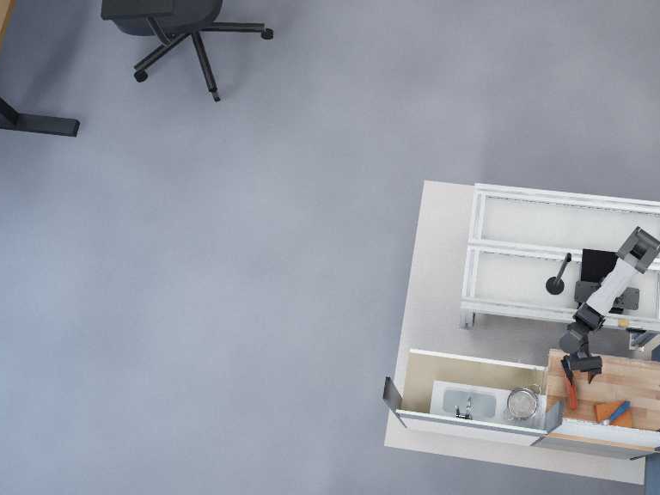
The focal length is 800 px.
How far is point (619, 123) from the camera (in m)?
3.260
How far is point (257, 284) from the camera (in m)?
3.156
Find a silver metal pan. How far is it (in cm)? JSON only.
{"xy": [518, 400], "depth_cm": 242.7}
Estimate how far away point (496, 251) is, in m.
2.606
